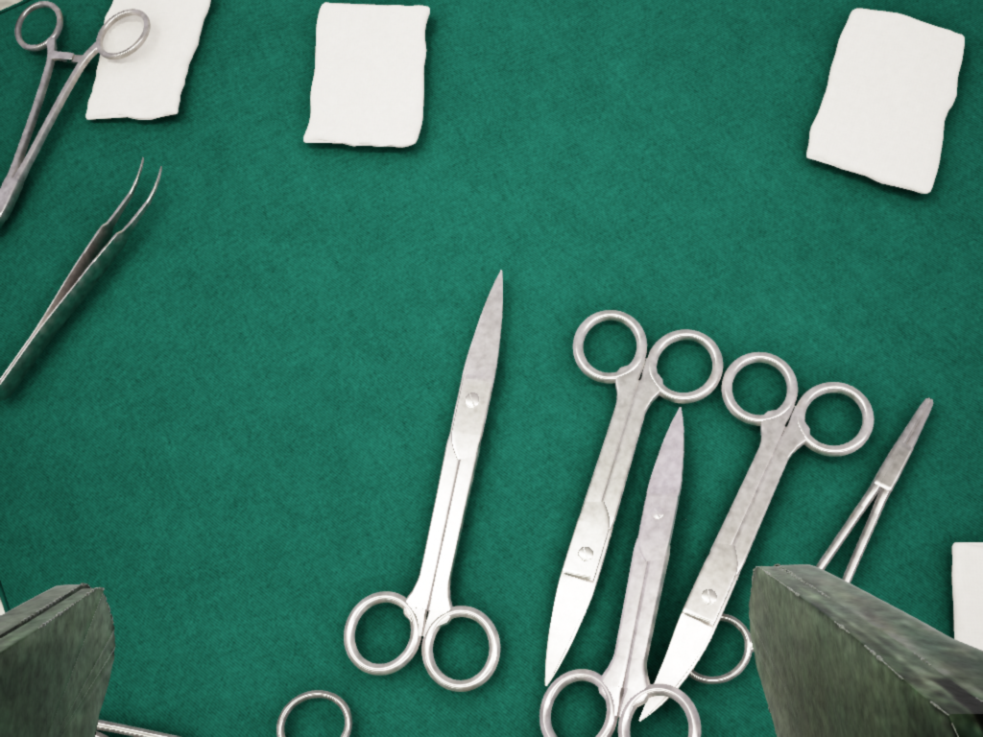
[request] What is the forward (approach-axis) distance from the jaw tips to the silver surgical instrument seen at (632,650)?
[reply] 0.113 meters
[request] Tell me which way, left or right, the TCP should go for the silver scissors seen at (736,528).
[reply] Right
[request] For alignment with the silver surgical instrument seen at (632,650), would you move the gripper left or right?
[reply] Right
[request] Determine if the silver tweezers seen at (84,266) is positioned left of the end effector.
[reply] Yes
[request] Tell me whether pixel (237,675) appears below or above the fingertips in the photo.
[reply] Below
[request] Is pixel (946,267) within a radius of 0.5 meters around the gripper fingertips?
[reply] Yes
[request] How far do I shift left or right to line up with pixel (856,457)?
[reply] Right: 0.142 meters
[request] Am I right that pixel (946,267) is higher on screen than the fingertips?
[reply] Yes
